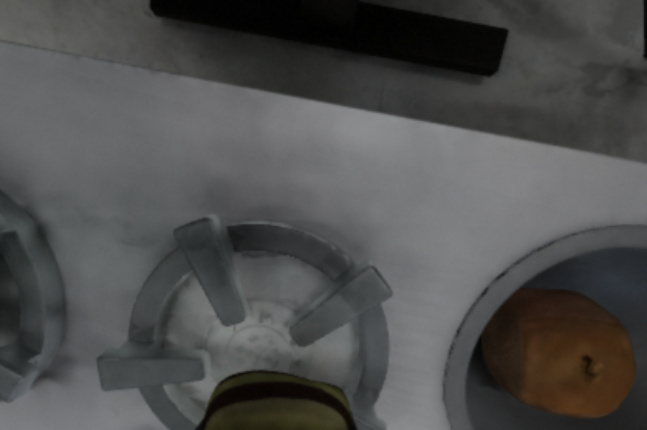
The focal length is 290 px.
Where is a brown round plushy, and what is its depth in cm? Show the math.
Location: (548, 333)
Opposite edges: (524, 404), (597, 303)
Size in pixels = sqrt((597 - 524)**2 + (404 - 303)**2) = 125 px
Physical size ~ 7.2 cm
Depth = focal length * physical size / size in pixels = 290 * 7.2 / 125 = 16.7 cm
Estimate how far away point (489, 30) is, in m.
0.492
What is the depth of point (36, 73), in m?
0.133
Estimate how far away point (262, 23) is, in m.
0.493
